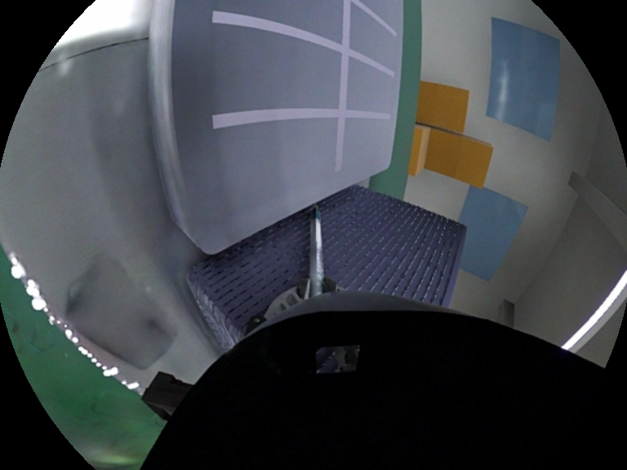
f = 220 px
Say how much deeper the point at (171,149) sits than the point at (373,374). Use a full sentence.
The depth gap between the point at (373,374) and the farther point at (171,149) is 6.6cm.
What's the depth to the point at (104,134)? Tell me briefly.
The depth of the point at (104,134) is 9.1cm.
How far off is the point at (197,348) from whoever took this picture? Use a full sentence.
Relative to the camera, the point at (197,348) sits at a depth of 23.5cm.
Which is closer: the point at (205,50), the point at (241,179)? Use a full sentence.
Measured from the camera, the closer of the point at (205,50) and the point at (241,179) is the point at (205,50).
